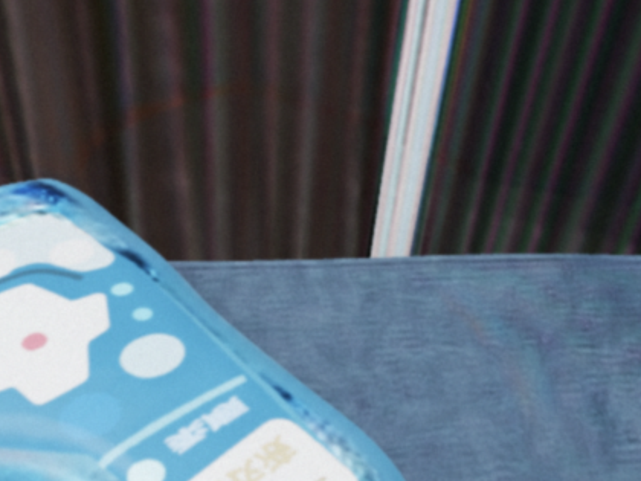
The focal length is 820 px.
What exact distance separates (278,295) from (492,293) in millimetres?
96

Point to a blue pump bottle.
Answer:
(121, 385)

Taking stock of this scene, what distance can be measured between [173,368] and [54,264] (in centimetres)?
6.0

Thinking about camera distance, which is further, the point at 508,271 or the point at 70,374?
the point at 508,271

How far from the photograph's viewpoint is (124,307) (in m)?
0.260

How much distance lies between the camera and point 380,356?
0.335m

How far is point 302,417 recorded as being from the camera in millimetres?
237

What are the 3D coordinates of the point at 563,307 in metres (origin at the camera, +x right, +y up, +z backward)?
(0.109, -0.030, -0.366)

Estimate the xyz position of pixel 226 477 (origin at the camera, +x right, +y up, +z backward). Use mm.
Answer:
(-25, -63, -218)

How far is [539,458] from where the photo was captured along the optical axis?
0.990ft

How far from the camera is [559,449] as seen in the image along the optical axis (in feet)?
1.003

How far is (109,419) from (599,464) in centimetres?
18.1

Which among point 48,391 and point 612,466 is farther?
point 612,466

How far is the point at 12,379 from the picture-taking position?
23.3 centimetres

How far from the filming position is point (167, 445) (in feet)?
0.730

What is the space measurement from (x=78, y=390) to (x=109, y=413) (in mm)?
12

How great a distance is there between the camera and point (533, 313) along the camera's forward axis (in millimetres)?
362
